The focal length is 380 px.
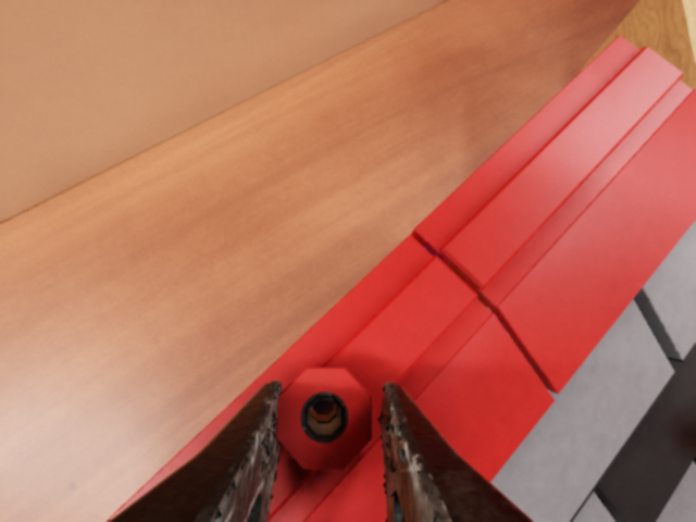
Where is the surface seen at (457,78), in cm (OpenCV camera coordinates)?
(12.7, -21.2, 44.7)

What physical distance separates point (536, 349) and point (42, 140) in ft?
1.292

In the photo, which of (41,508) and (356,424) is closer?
(356,424)

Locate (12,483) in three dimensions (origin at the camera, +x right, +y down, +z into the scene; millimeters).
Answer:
(-267, 177, 306)

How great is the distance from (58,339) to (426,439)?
38.4 centimetres

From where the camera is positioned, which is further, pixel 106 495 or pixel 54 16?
pixel 106 495

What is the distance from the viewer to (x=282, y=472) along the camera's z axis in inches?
3.82

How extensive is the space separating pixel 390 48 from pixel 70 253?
1.336 ft

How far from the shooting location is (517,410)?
0.120 meters

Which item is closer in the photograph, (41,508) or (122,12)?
(122,12)

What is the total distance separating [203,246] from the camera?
14.60 inches

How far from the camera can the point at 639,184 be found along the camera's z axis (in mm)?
136

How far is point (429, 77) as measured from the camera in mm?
445

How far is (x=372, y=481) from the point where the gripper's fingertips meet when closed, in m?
0.028

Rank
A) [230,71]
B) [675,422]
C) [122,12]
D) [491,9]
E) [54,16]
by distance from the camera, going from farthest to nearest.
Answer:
[491,9]
[230,71]
[122,12]
[54,16]
[675,422]

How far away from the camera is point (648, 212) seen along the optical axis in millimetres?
138

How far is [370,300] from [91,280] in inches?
13.49

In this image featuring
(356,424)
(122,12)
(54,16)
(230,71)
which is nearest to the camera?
(356,424)

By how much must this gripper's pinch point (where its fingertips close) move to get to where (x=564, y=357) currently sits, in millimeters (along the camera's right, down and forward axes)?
(77, -3, 30)

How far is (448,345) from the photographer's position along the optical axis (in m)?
0.112

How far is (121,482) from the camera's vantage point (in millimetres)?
311

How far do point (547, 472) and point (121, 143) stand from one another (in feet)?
1.367

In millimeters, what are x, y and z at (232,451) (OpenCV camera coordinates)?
(-18, 30, 61)

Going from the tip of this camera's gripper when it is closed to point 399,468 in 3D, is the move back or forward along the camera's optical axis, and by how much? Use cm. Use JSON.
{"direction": "back", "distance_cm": 2.6}

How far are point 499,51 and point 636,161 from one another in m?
0.402

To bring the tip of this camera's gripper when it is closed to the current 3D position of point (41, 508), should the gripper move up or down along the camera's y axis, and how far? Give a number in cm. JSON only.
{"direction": "down", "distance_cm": 16.0}

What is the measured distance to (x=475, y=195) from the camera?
0.414 ft
